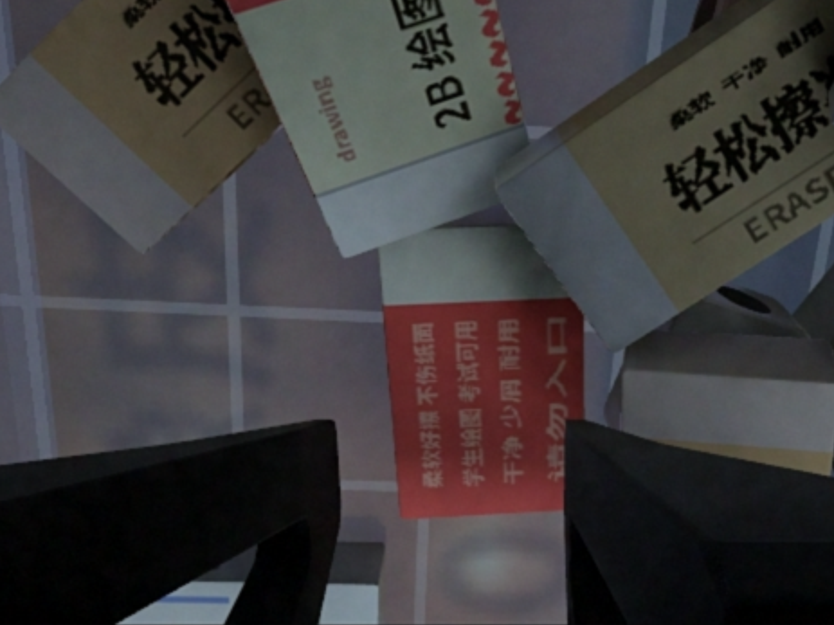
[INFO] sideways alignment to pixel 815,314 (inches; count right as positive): 2
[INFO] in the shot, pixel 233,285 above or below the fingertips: above
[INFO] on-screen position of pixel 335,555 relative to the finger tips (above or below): below
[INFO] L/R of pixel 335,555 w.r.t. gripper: left
